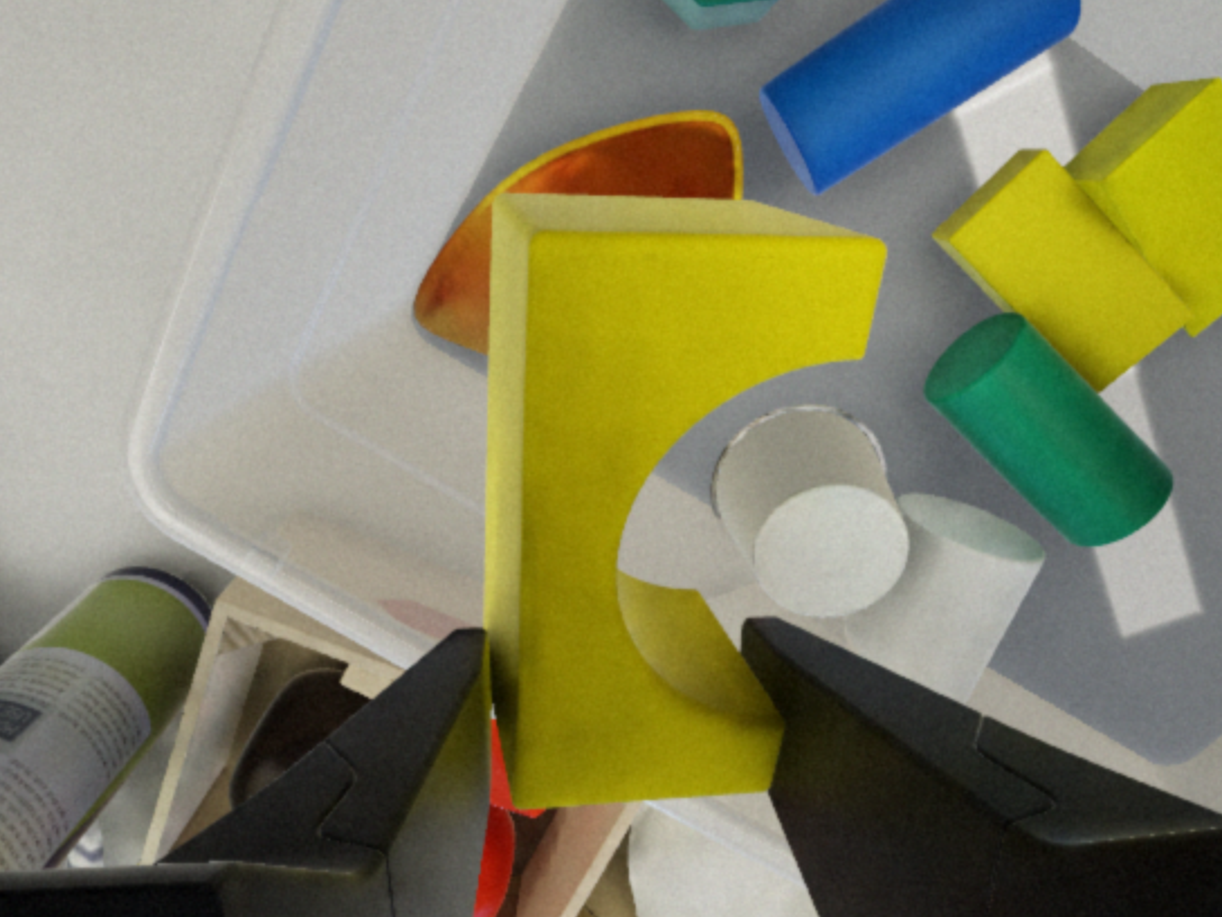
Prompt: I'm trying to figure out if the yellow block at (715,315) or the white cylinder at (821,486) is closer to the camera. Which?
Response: the yellow block

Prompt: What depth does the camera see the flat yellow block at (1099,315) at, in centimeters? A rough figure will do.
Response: approximately 22 centimeters

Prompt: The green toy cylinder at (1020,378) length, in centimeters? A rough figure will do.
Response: approximately 7 centimeters

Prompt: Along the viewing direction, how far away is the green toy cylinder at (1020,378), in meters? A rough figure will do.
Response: approximately 0.21 meters

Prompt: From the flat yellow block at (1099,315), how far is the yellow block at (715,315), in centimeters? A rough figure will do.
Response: approximately 20 centimeters

